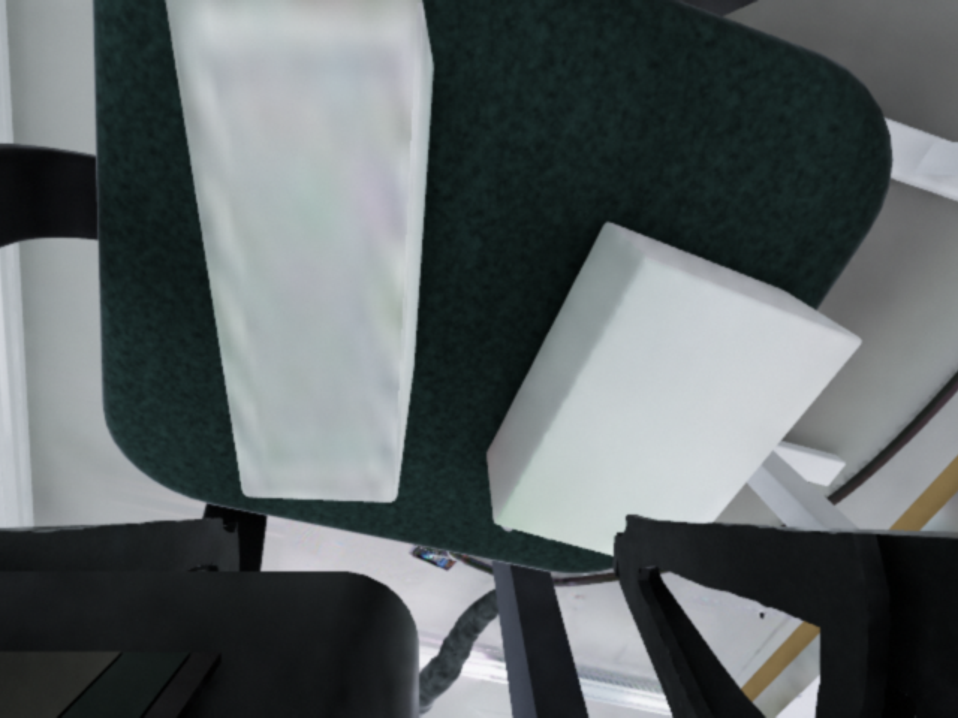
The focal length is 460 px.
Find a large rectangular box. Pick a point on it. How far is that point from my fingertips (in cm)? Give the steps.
Where the fingertips would meet: at (428, 549), depth ~ 11.1 cm
Large rectangular box: at (270, 111), depth ~ 15.1 cm
Forward = object depth - fingertip depth = 15.1 - 11.1 = 4.0 cm
Right of the fingertips ~ -5.3 cm
Down from the fingertips ~ -12.7 cm
Total distance = sqrt(forward**2 + right**2 + down**2) = sqrt(4.0**2 + (-5.3)**2 + (-12.7)**2) = 14.3 cm
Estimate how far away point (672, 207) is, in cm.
30.3
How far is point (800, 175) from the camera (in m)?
0.296
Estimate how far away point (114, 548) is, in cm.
6.8
